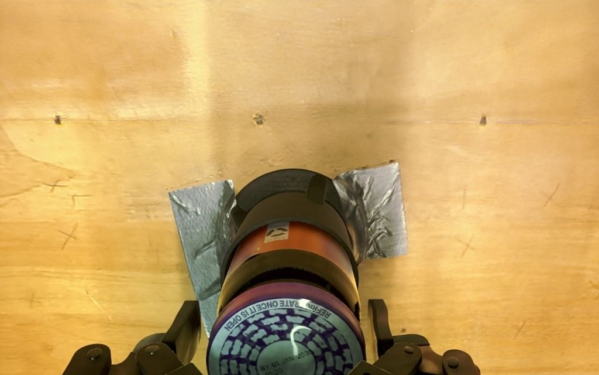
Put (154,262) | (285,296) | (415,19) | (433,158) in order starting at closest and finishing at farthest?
(285,296) → (415,19) → (433,158) → (154,262)

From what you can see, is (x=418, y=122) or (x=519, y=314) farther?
(x=519, y=314)

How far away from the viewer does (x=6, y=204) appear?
0.929 ft

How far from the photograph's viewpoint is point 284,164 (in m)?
0.28

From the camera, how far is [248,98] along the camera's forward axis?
0.26 meters

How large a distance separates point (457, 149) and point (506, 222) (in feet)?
0.22

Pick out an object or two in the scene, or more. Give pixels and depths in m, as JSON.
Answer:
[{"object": "dark taped holder", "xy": [284, 193], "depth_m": 0.267}]

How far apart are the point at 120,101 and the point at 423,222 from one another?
0.23m

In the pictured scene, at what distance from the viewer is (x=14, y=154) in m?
0.27

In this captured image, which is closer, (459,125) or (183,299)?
(459,125)

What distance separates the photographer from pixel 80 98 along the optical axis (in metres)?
0.26

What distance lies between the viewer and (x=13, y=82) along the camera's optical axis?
10.30 inches

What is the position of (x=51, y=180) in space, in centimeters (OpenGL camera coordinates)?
(-17.7, 0.5, -27.8)

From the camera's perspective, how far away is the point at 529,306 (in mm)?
301

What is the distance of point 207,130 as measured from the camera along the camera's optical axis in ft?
0.88

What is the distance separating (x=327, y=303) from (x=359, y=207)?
0.14 metres

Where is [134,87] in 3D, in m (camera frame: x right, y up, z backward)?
(-0.111, 0.067, -0.262)

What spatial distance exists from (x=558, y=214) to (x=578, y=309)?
3.24 inches
